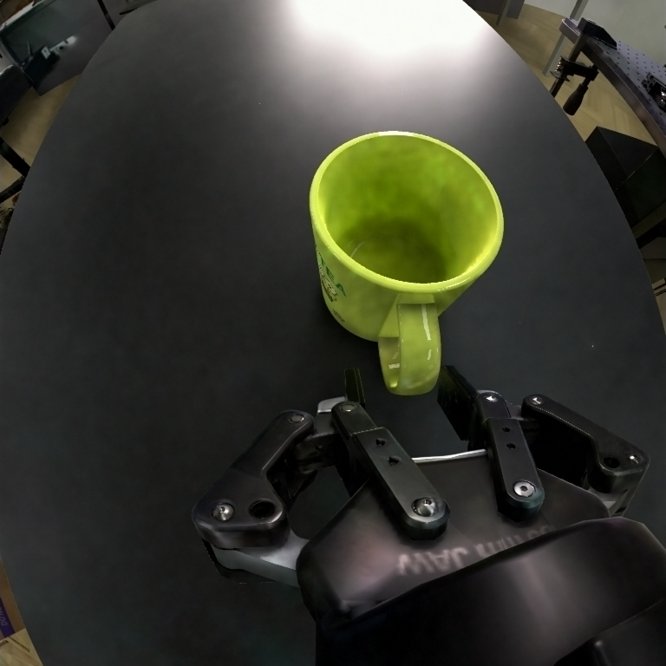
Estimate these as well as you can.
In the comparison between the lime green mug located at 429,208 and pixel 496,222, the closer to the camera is pixel 496,222.
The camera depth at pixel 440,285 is 0.121 metres.
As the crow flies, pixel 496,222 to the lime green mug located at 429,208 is 0.062 metres.
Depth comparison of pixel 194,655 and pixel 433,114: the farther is pixel 433,114.
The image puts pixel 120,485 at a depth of 0.189 metres.
